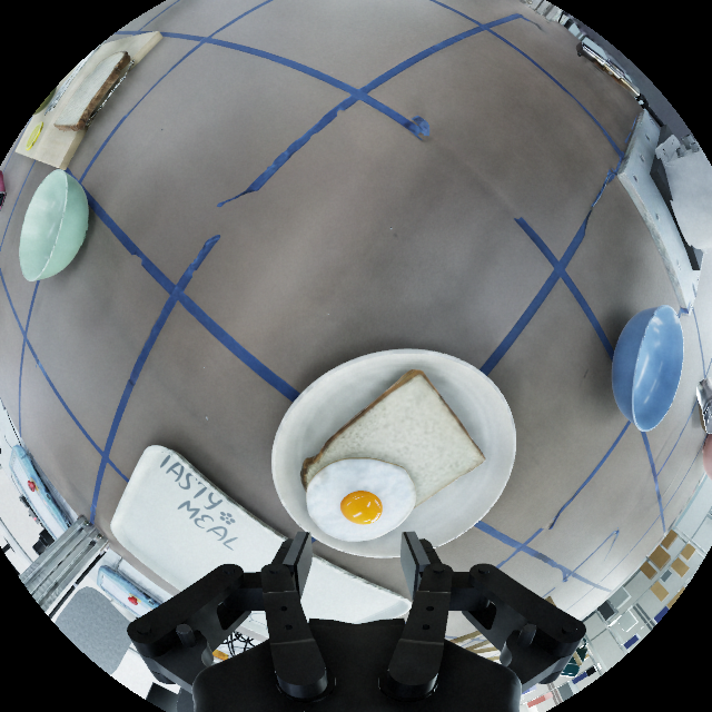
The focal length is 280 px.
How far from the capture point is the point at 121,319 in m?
0.201

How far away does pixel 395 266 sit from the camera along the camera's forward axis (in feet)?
0.653

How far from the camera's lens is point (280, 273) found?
198 mm

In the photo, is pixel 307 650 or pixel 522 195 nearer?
pixel 307 650

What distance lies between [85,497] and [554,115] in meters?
0.812

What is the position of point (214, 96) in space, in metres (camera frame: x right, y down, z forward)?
(-0.141, -0.257, 0.163)

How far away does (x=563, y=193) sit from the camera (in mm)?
185

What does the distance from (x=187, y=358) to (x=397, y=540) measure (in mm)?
255

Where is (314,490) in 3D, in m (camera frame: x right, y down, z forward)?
(-0.033, 0.106, 0.202)

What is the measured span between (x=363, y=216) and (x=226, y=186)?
0.119m

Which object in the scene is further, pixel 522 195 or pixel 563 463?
pixel 563 463

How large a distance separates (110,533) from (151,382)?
334 mm

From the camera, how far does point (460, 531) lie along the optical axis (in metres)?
0.210

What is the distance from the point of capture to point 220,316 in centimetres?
20.3

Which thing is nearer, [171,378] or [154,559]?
[171,378]

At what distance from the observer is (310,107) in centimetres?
17.1

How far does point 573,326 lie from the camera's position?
0.208 metres
